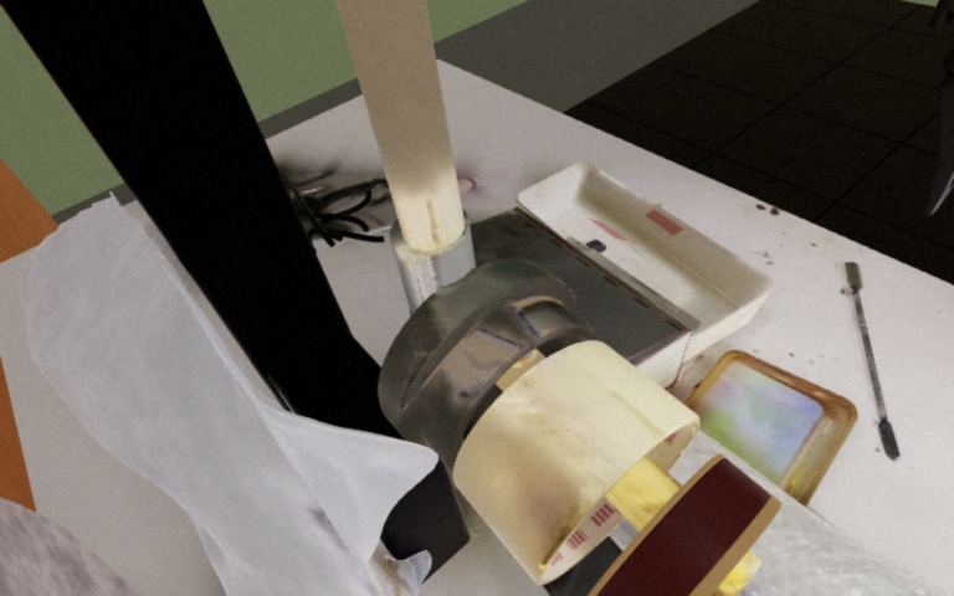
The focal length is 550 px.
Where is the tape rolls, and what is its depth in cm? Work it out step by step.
Location: (523, 471)
Edges: (490, 528), (644, 375)
Apparent size = sqrt((644 - 490)^2 + (528 - 375)^2) = 217 px
True size ≈ 7.9 cm
Distance from the camera = focal length * true size / apparent size = 550 * 7.9 / 217 = 20.0 cm
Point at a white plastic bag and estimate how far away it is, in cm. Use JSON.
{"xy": [81, 294], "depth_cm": 18.4}
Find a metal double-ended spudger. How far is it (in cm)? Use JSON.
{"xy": [888, 440], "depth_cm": 34.9}
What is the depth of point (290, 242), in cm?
24.0
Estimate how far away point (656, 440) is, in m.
0.18
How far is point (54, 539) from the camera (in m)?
0.23
